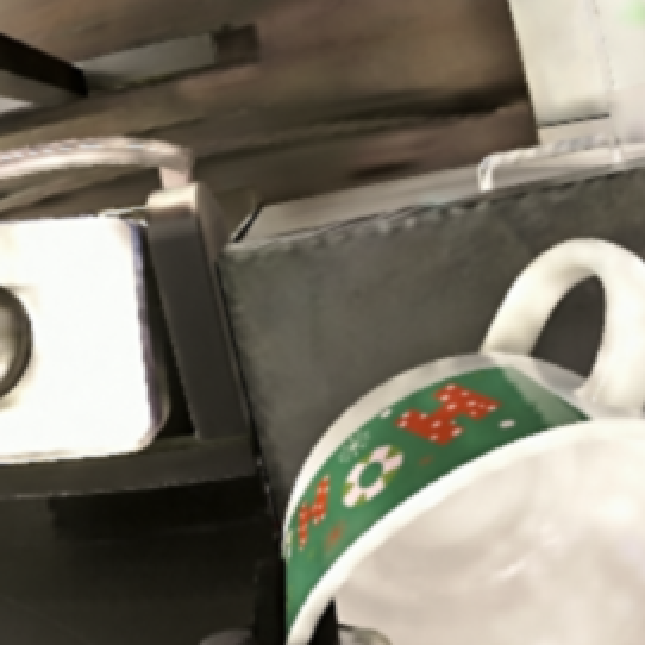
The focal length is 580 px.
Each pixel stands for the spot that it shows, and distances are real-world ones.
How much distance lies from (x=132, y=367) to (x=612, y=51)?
756 mm

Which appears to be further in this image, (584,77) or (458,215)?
(584,77)

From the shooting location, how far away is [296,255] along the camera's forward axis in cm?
20.2

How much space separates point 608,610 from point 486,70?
3.587ft

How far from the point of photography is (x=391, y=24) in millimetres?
1022

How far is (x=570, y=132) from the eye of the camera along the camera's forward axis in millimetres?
815

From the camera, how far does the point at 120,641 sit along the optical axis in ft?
0.774

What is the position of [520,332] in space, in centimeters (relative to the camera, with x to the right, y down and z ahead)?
(6.2, 0.4, 17.9)

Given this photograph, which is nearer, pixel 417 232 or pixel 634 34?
pixel 417 232

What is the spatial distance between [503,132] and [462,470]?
3.647 feet

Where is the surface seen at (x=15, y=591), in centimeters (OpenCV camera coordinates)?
(-13.6, 13.1, 22.7)

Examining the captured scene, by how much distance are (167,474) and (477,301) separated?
132mm

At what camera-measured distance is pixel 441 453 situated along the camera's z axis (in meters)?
0.117

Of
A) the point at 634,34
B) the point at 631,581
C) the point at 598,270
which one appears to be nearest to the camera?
the point at 598,270

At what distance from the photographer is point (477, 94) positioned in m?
1.066

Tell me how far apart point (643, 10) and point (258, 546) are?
82.8cm

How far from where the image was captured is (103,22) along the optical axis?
98.1 cm

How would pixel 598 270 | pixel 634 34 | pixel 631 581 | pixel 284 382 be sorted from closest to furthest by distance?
pixel 598 270 → pixel 631 581 → pixel 284 382 → pixel 634 34

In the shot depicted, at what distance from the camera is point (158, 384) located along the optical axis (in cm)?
21.5

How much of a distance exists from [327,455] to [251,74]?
1.018 metres

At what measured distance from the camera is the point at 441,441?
0.398 feet

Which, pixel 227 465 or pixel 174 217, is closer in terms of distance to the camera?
pixel 174 217

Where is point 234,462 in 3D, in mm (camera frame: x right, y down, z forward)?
(-32, 53, 214)
